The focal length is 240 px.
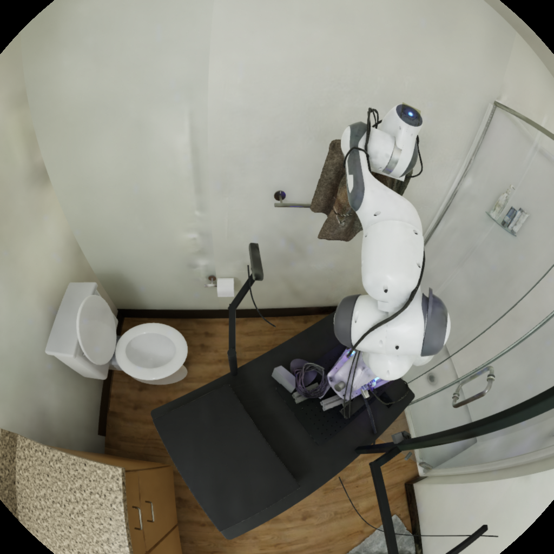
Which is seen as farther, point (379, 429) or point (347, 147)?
point (379, 429)

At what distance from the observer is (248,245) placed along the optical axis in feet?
4.453

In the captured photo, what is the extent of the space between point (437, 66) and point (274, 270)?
1470 mm

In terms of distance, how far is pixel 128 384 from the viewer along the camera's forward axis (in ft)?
4.713

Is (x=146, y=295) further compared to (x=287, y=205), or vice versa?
(x=146, y=295)

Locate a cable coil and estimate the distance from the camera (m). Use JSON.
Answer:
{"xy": [301, 391], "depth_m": 0.837}

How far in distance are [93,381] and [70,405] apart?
311mm

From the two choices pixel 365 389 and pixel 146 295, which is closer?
pixel 365 389

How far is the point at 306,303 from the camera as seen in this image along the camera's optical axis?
1900 millimetres

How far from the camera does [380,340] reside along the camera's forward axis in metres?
0.375

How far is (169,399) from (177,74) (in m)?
1.823

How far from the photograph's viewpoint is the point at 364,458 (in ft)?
4.258

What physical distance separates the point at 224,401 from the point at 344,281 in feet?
4.063

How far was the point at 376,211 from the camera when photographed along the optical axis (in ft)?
1.237

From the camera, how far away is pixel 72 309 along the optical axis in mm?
941

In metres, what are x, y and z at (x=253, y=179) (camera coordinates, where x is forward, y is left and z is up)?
(1.048, 0.107, 0.440)

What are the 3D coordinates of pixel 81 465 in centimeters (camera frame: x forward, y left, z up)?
(47.2, 67.9, -65.6)

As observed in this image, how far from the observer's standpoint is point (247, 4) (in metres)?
0.452
